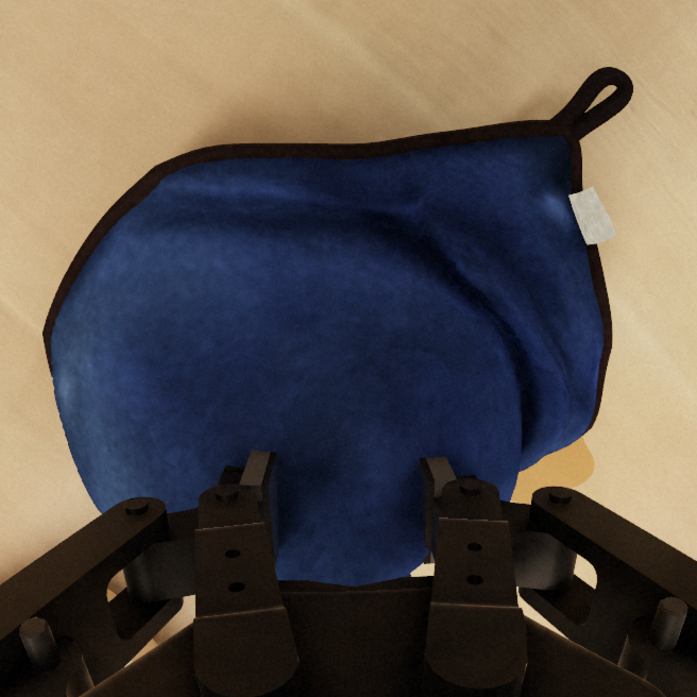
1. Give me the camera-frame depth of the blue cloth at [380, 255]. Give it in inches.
I'd say 6.6 in.
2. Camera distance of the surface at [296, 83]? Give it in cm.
It's roughly 21.9 cm from the lens.
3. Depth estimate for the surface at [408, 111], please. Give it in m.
The camera is 0.222 m from the surface at [408, 111].
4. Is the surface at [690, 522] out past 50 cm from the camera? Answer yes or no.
No
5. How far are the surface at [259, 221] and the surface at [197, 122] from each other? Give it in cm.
Around 7.8 cm, point to point.
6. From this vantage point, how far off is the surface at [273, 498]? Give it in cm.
About 12.7 cm from the camera.
